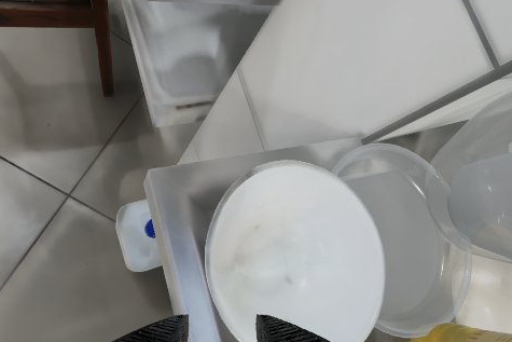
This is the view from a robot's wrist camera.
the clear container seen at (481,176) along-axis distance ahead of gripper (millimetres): 124
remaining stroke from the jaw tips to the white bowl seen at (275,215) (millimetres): 115
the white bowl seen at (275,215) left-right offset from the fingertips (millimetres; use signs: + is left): -43
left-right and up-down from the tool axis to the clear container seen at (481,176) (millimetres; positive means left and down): -220, -63
